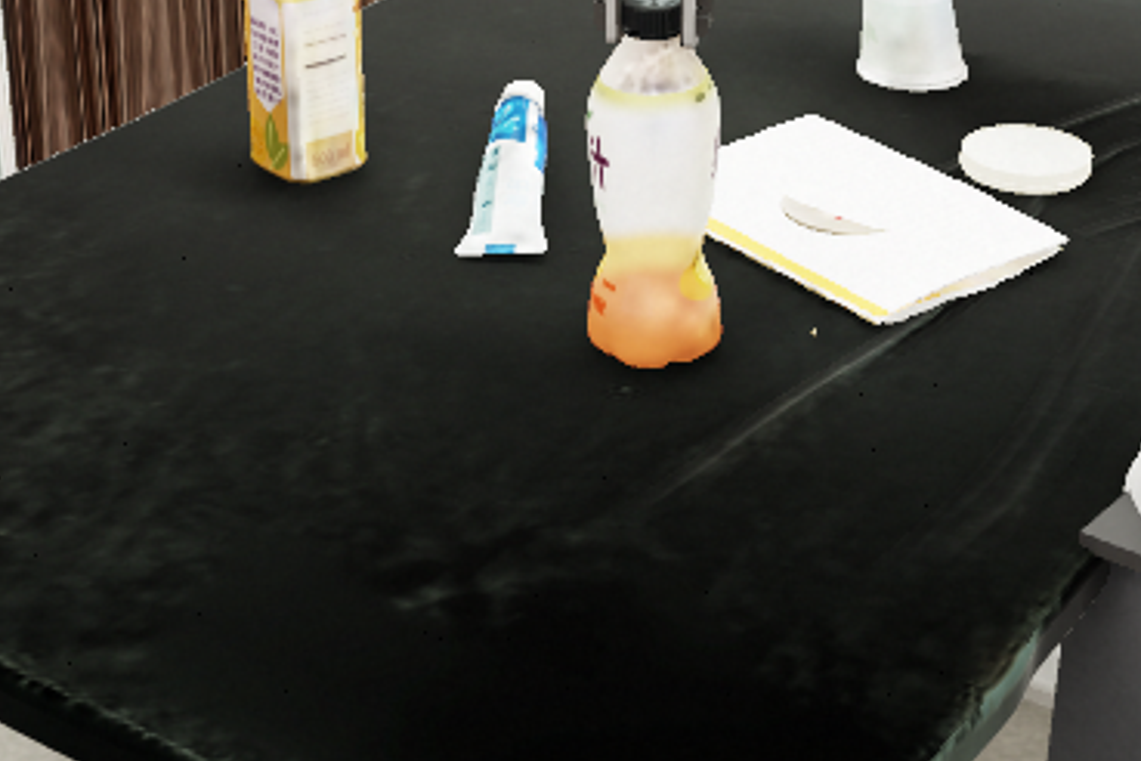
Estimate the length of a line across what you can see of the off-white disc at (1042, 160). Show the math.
True size ≈ 7.6 cm
Edges: (962, 151), (1091, 167)
Size in the image = sqrt((1091 - 962)^2 + (167 - 151)^2) = 130 px
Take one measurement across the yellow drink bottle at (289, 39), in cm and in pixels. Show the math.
True size ≈ 6.9 cm
Edges: (247, 41), (361, 37)
Size in the image = sqrt((361 - 247)^2 + (41 - 37)^2) = 114 px
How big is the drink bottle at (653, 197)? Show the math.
True size ≈ 17.4 cm
Edges: (653, 40), (653, 368)
Size in the image = 368 - 40 = 328 px
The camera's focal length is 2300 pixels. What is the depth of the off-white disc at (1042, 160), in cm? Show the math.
Distance from the camera = focal length * true size / size in the image = 2300 * 7.6 / 130 = 134.5 cm
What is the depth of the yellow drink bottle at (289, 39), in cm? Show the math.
Distance from the camera = focal length * true size / size in the image = 2300 * 6.9 / 114 = 139.2 cm
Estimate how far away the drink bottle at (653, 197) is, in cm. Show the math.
Distance from the camera = focal length * true size / size in the image = 2300 * 17.4 / 328 = 122.0 cm
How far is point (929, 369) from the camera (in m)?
1.192
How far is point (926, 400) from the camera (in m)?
1.163
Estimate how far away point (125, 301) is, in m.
1.286
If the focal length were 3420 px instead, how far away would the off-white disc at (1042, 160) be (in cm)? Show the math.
Distance from the camera = focal length * true size / size in the image = 3420 * 7.6 / 130 = 199.9 cm
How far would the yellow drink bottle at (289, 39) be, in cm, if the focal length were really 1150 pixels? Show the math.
Distance from the camera = focal length * true size / size in the image = 1150 * 6.9 / 114 = 69.6 cm
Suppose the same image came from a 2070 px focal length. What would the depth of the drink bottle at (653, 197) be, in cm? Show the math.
Distance from the camera = focal length * true size / size in the image = 2070 * 17.4 / 328 = 109.8 cm
